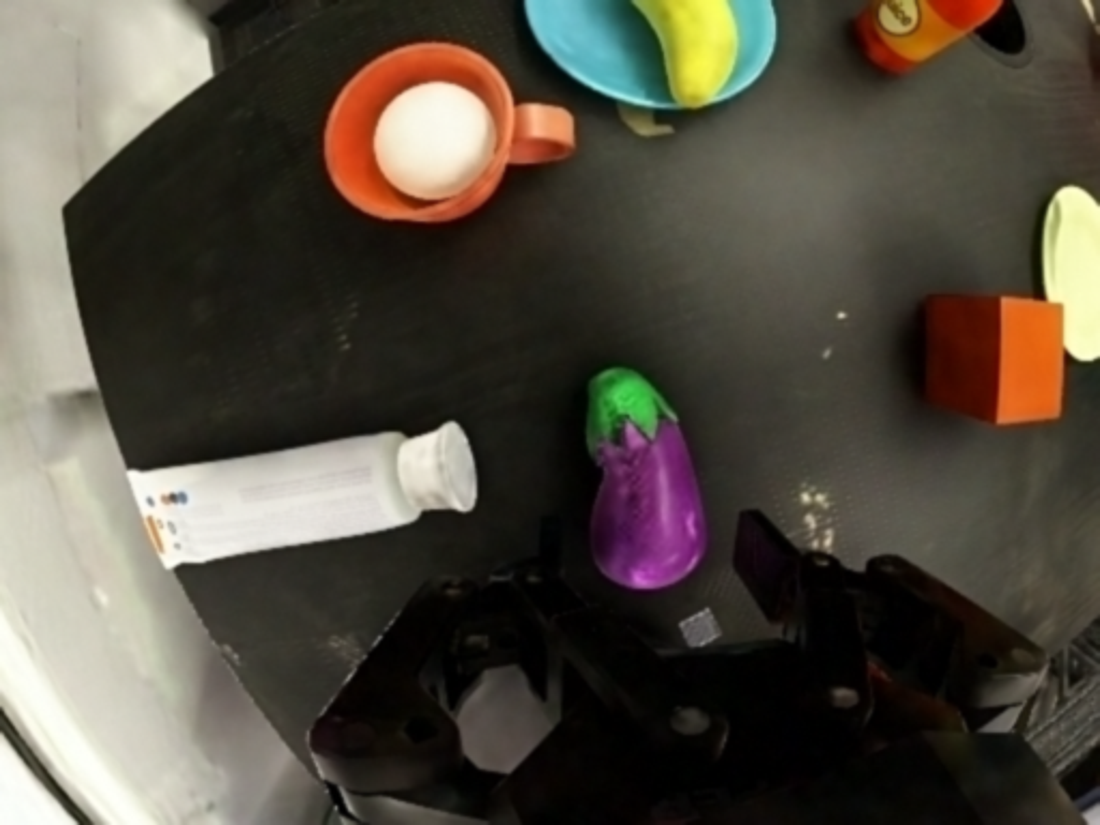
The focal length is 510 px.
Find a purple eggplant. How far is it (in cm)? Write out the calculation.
Position in the image: (639, 430)
Edge pixels: (642, 378), (650, 588)
Size in the image = sqrt((650 - 642)**2 + (588 - 378)**2) = 210 px
Real size ~ 6.9 cm
Distance = focal length * real size / size in the image = 510 * 6.9 / 210 = 16.8 cm
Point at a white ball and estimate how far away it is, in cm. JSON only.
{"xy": [441, 153], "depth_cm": 13.2}
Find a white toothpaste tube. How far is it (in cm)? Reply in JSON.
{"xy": [364, 499], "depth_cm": 15.9}
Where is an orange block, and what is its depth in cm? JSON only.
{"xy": [1017, 355], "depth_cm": 12.9}
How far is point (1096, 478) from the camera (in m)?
0.185
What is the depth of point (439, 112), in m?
0.127
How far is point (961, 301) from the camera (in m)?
0.148
